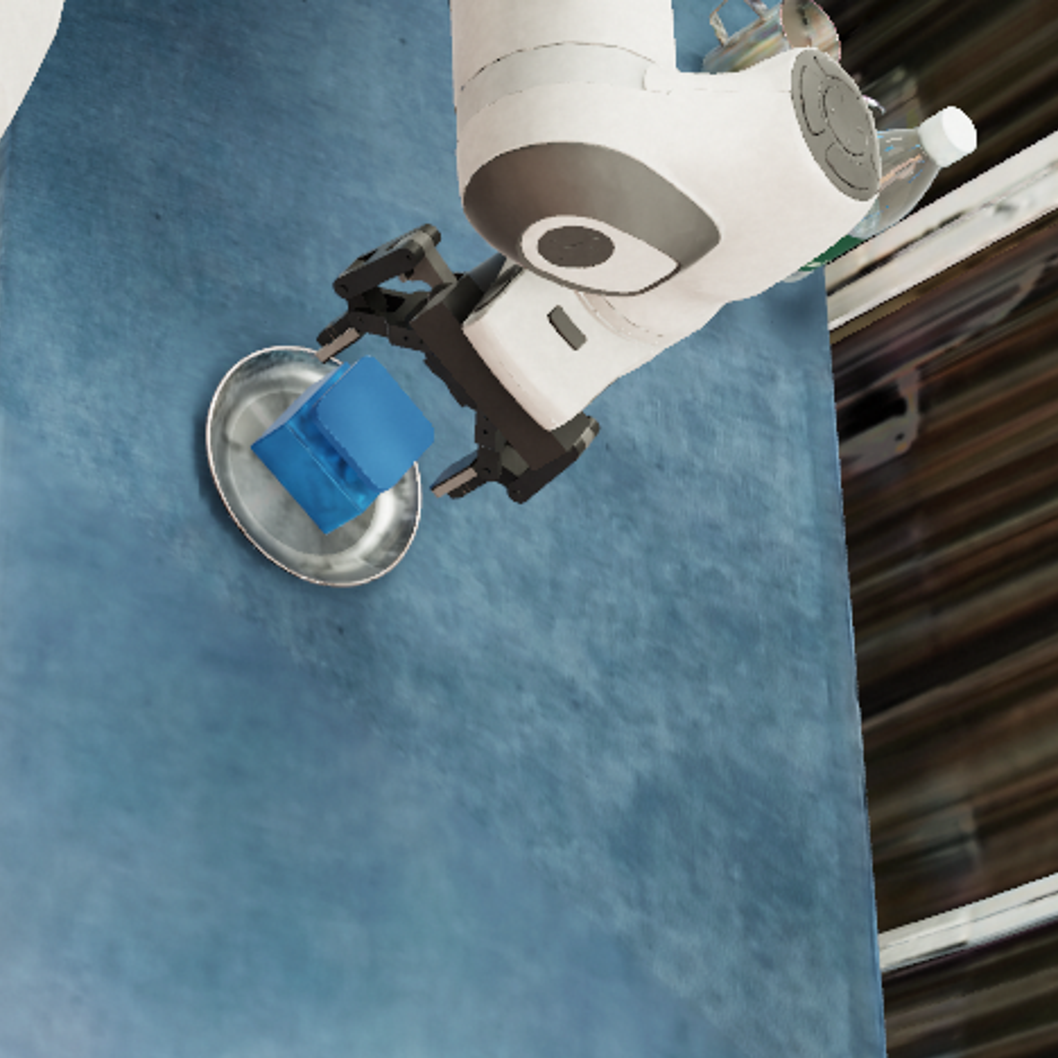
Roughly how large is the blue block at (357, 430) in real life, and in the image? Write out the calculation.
Physical span ≈ 8.2 cm
Endpoints: (287, 491), (404, 391)
Apparent span = sqrt((404 - 287)^2 + (491 - 391)^2) = 154 px
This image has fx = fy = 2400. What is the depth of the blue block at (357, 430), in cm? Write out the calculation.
Distance = focal length * physical span / apparent span = 2400 * 8.2 / 154 = 127.8 cm
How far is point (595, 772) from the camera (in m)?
1.356
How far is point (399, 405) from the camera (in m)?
1.274
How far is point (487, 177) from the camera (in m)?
0.982
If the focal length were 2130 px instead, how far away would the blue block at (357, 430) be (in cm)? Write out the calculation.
Distance = focal length * physical span / apparent span = 2130 * 8.2 / 154 = 113.4 cm
